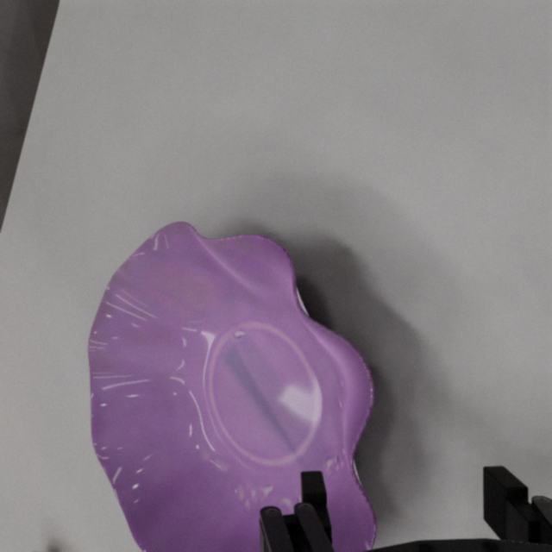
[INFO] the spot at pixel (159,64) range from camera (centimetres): 38.9
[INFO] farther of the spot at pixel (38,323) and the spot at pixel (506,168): spot at pixel (38,323)
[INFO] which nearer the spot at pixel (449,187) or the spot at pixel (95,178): spot at pixel (449,187)
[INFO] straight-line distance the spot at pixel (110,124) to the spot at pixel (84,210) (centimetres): 7.9
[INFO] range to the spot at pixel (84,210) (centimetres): 46.0
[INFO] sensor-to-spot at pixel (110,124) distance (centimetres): 43.0
